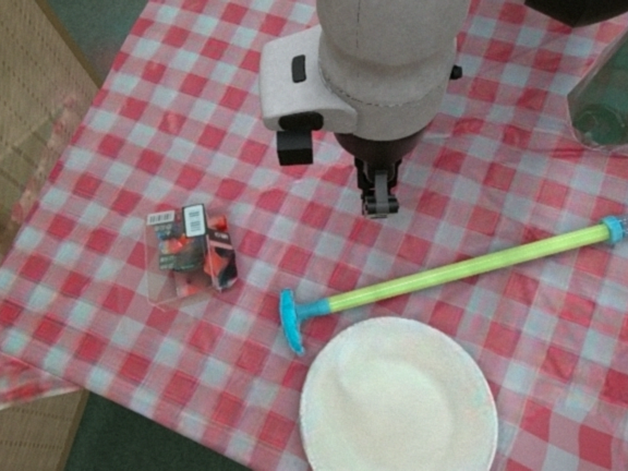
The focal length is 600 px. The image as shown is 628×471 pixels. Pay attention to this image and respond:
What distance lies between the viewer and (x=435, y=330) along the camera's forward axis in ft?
2.19

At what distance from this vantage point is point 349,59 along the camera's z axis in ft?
1.16

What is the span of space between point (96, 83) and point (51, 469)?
0.90 metres

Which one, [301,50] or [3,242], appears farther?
[3,242]

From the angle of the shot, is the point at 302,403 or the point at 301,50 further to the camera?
the point at 302,403

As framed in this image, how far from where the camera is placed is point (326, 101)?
399 millimetres

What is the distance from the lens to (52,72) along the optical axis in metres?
1.22

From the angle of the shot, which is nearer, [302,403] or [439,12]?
[439,12]

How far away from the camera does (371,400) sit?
664 mm

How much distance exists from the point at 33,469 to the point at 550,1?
126.5cm

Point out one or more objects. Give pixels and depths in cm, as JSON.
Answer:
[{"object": "clear plastic container", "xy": [219, 234], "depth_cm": 72.0}]

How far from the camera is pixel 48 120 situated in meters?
1.18

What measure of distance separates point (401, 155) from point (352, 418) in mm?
324

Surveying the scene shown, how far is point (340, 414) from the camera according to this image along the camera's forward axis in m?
0.66

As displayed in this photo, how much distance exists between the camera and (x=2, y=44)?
103.1 cm

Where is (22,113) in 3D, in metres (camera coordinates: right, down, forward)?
(-0.534, -0.223, 1.076)

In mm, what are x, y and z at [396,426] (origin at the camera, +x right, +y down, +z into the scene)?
(88, 205, 654)
